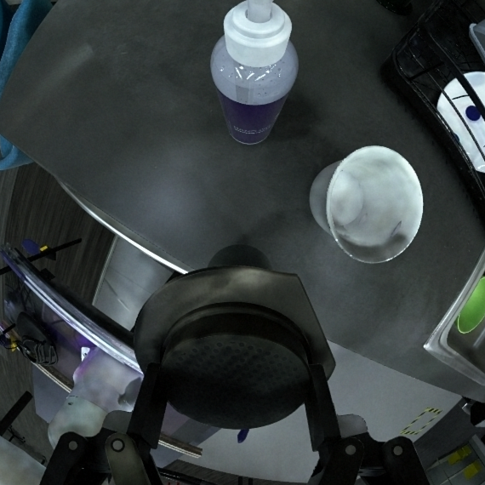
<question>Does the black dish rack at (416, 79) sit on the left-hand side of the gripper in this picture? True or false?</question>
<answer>False</answer>
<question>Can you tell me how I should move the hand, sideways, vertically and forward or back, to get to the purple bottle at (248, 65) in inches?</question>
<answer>Right by 0 inches, up by 5 inches and forward by 2 inches</answer>
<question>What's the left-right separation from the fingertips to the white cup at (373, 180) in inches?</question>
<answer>Right by 5 inches</answer>
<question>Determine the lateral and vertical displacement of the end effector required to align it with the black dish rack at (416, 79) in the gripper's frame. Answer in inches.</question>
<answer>Right by 9 inches and up by 8 inches</answer>
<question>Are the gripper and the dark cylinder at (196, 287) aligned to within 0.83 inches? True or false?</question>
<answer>False</answer>
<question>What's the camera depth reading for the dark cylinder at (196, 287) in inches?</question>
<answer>Approx. 4 inches</answer>
